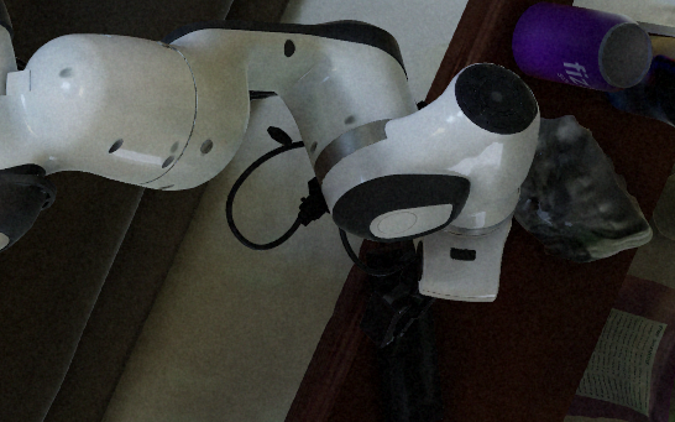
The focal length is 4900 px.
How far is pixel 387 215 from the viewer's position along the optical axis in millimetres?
3873

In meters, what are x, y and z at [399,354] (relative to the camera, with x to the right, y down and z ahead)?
(0.053, 0.122, 4.168)

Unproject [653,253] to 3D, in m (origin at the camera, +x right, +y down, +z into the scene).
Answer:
(0.295, 0.039, 4.577)

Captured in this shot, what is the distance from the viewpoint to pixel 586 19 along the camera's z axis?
4161 mm

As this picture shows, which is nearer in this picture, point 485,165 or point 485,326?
point 485,165

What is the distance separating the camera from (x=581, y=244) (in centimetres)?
424.7

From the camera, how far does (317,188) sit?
13.164ft

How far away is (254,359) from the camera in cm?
437.2

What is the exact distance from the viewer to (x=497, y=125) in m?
3.856

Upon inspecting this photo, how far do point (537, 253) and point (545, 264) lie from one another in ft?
0.049

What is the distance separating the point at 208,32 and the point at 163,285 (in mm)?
757

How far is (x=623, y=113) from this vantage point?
4315mm

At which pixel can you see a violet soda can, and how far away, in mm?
(591, 50), 4139 mm

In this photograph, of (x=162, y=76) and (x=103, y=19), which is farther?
(x=103, y=19)

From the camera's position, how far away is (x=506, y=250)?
425.4 cm

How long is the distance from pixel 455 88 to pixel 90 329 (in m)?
0.701

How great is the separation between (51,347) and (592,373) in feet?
1.616

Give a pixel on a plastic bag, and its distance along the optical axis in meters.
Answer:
(576, 223), 4.217 meters
